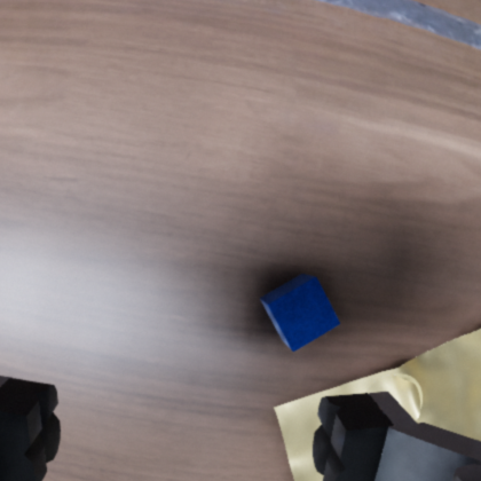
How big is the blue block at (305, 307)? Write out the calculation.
Actual size ≈ 2.7 cm
Edges: (274, 325), (326, 296)
Size in the image = √((326 − 274)² + (325 − 296)²) = 60 px
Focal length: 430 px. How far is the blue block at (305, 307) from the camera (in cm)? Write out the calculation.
Distance = focal length × actual size / size in the image = 430 × 2.7 / 60 = 19.4 cm
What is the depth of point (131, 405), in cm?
20.1
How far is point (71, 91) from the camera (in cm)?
21.5
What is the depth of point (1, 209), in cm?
21.0
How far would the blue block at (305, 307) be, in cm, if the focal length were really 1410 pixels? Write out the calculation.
Distance = focal length × actual size / size in the image = 1410 × 2.7 / 60 = 63.5 cm
